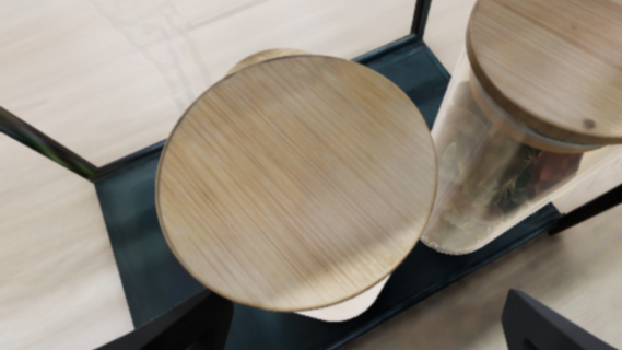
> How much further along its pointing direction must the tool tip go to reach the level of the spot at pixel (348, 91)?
0.9 centimetres.
